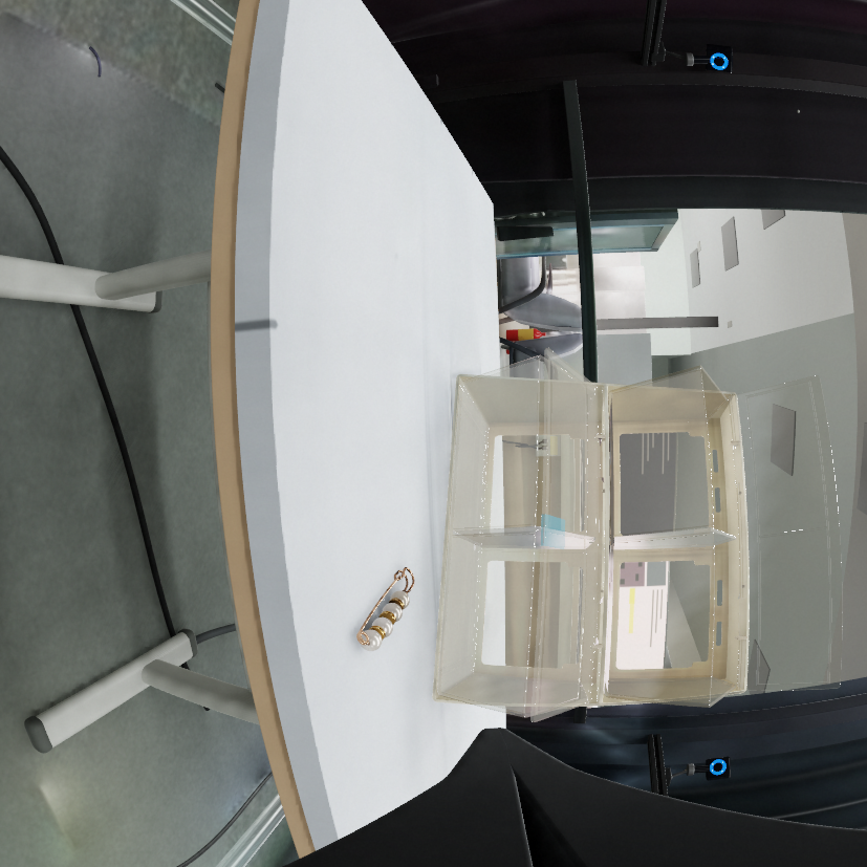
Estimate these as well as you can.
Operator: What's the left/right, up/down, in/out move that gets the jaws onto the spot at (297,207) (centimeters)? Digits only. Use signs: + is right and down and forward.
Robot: -7.1, -14.9, 10.7
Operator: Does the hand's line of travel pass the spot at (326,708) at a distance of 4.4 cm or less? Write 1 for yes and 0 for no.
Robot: 0
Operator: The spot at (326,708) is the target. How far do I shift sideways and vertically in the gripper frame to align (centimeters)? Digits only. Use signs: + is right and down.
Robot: -6.4, 6.5
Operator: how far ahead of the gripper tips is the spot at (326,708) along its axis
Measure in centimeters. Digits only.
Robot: 13.0
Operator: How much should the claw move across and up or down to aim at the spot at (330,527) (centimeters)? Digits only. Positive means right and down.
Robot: -6.1, -1.8
